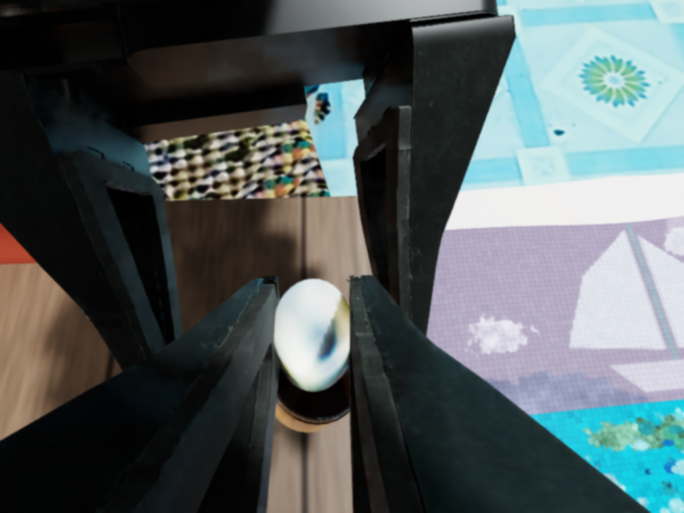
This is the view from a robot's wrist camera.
Question: Give me the range from the camera to the spot at pixel x=98, y=92. [cm] Format: JSON
Answer: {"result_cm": 10.8}

Question: Is the spot at pixel x=599, y=299 more remote from the camera than the spot at pixel x=89, y=136? Format: JSON
Answer: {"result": true}

Question: I need to know if the spot at pixel x=63, y=217 is closer than 4 cm to the camera. Format: JSON
Answer: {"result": false}

Question: does the spot at pixel x=586, y=459 sit further than 30 cm away from the lens
Format: JSON
Answer: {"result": false}

Question: Estimate how far from the lens the spot at pixel x=424, y=10 is. [cm] Format: JSON
Answer: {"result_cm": 8.4}

Question: distance camera the spot at pixel x=427, y=226
[cm] Format: JSON
Answer: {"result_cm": 10.0}

Question: Please compute the straight-line distance between the spot at pixel x=89, y=136 and the spot at pixel x=424, y=10. [cm] Format: JSON
Answer: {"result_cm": 7.4}

